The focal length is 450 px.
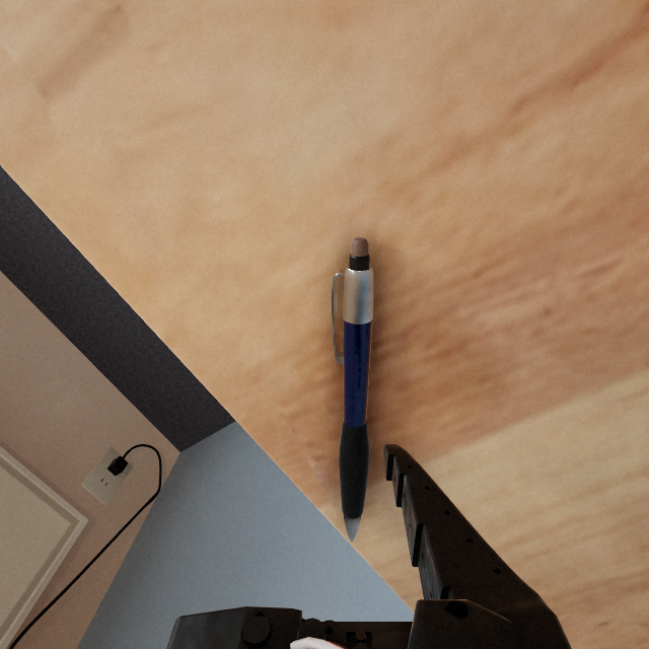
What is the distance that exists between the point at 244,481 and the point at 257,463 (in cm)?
4.0

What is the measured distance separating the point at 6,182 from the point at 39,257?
0.158 m

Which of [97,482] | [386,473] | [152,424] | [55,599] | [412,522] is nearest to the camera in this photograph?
[412,522]

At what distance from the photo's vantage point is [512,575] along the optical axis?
0.104 meters

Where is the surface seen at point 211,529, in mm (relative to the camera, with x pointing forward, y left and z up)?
(796, 199, -362)

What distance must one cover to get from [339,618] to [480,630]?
0.492 metres

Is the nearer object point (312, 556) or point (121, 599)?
point (312, 556)

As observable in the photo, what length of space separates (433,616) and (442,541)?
32 millimetres

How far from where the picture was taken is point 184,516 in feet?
2.939

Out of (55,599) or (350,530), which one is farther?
(55,599)

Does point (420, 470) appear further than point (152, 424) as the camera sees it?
No

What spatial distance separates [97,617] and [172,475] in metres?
0.339

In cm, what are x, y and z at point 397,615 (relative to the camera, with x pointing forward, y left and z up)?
(45.8, -7.3, -29.4)

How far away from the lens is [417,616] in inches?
3.36

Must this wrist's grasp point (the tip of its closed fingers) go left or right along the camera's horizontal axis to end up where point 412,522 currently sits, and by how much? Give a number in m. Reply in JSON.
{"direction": "right", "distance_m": 0.020}

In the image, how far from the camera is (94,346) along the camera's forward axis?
1064 millimetres

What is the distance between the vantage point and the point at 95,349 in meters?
1.068

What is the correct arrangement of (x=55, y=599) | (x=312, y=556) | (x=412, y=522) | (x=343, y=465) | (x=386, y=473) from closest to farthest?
(x=412, y=522) → (x=386, y=473) → (x=343, y=465) → (x=312, y=556) → (x=55, y=599)

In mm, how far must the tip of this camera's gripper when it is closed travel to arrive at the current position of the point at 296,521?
572

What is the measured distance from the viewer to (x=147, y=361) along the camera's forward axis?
1.071 meters

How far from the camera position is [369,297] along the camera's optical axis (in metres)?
0.156

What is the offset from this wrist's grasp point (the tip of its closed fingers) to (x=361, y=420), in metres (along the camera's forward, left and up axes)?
(0.018, -0.010, 0.006)

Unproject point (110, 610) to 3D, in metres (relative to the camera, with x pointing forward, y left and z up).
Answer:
(0.787, 0.373, -0.499)

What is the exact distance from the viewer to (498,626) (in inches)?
3.40

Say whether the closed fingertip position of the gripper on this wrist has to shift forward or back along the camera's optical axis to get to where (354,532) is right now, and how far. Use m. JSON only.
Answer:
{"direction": "forward", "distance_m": 0.045}

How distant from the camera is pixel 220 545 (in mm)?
743

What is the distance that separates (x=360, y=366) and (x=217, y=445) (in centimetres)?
98.6
